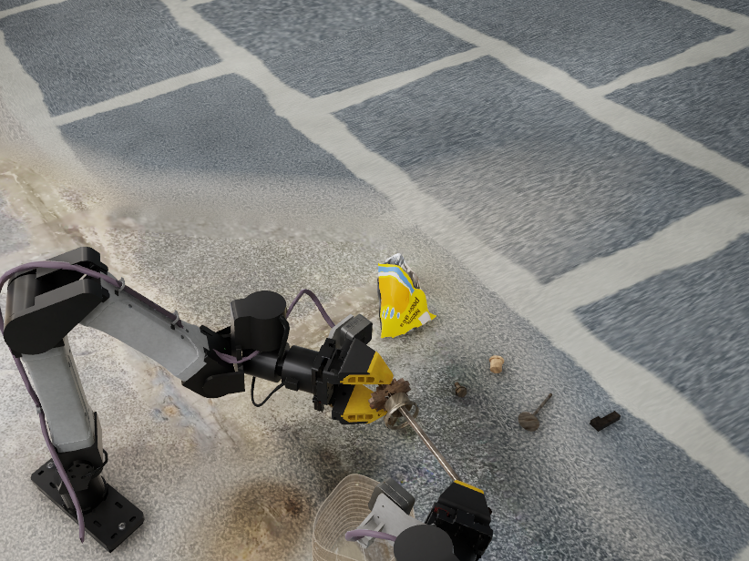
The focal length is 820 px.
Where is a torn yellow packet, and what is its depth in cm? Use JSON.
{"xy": [410, 305], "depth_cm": 142.2}
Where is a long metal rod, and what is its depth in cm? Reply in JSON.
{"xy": [436, 453], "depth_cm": 99.4}
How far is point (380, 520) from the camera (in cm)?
90.7
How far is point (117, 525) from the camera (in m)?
1.17
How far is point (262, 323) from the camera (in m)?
1.04
